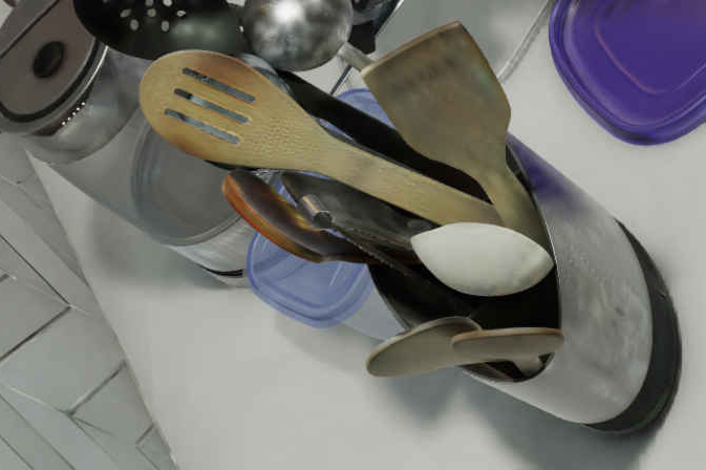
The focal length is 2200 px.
Question: Report the depth value at the slotted wooden utensil @ (x=280, y=141). Answer in feet.
Answer: About 4.2ft.

